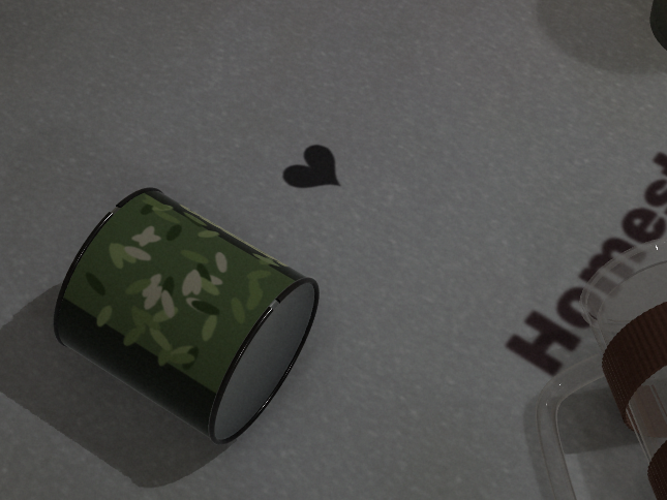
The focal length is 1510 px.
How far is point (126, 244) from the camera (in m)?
0.58
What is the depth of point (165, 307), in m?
0.56
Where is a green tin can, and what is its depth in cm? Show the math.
Pixel: (201, 327)
Endpoints: (134, 389), (234, 234)
Size in pixels = sqrt((234 - 134)^2 + (389 - 234)^2) = 184 px
Real size: about 7.1 cm
Distance from the camera = focal length * real size / size in pixels = 1510 * 7.1 / 184 = 58.3 cm
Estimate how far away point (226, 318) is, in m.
0.56
